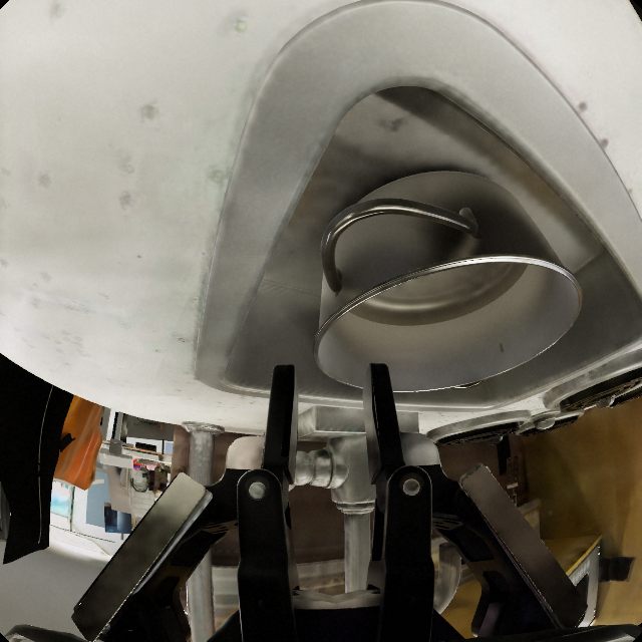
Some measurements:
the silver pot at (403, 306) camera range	0.209 metres.
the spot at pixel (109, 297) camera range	0.086 metres.
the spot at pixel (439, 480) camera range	0.075 metres.
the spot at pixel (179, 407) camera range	0.219 metres.
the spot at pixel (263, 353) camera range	0.174 metres.
